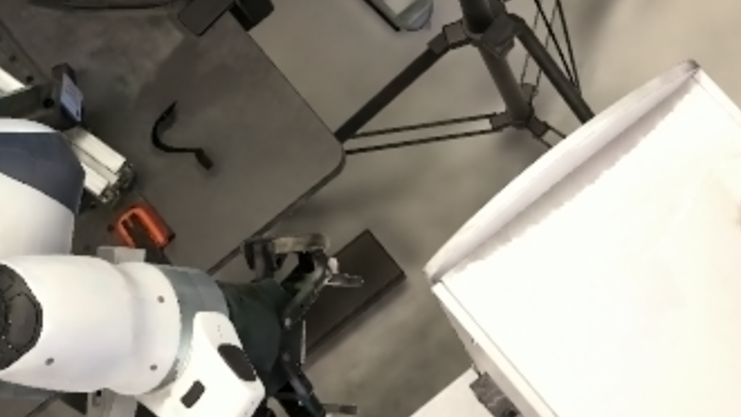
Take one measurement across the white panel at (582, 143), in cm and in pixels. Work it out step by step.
True size ≈ 24.5 cm
Edge pixels: (424, 273), (685, 60)
Apparent size = √((685 − 424)² + (273 − 60)²) = 337 px
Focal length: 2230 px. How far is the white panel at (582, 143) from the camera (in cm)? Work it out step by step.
Distance = focal length × true size / apparent size = 2230 × 24.5 / 337 = 162.1 cm
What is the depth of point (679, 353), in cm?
159.7
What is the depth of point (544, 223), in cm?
164.8
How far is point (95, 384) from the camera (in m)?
1.423
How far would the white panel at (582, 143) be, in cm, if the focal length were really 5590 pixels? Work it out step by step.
Distance = focal length × true size / apparent size = 5590 × 24.5 / 337 = 406.4 cm
